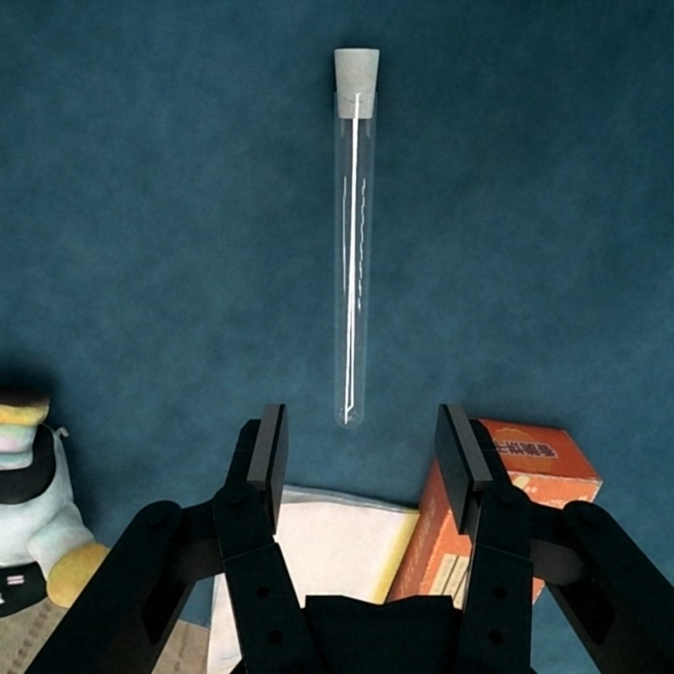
Depth to the white stopper at [357, 66], please.
200 millimeters

Give the depth of the glass test tube at [355, 316] relative to the camera.
259 millimeters

please estimate depth for pixel [311, 588]
392 millimeters

Does pixel [582, 293] appear deeper in the image than pixel [250, 481]?
yes

What's the z-distance of pixel [616, 608] from the camera?
98 millimeters

Estimate the distance between the camera and pixel [94, 397].
309 millimeters

Does pixel [318, 341] lie beyond 100 millimeters of the camera?
yes

distance from pixel [250, 481] to the glass test tube at [355, 316]?
147 millimeters

